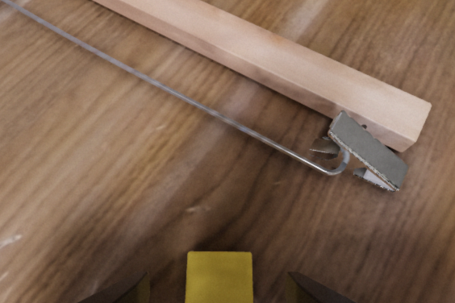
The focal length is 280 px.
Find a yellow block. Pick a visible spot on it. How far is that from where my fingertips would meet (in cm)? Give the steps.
Where the fingertips would meet: pixel (217, 285), depth ≈ 10.6 cm
Yellow block: pixel (210, 279), depth ≈ 10.7 cm
Forward = object depth − fingertip depth = 10.7 − 10.6 = 0.1 cm
Right of the fingertips ≈ -0.3 cm
Down from the fingertips ≈ -0.2 cm
Straight-line distance = √(forward² + right² + down²) = √(0.1² + (-0.3)² + (-0.2)²) = 0.4 cm
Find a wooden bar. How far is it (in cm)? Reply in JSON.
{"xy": [361, 141], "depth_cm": 13.5}
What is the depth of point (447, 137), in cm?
15.8
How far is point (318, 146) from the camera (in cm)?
15.4
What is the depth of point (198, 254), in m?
0.110
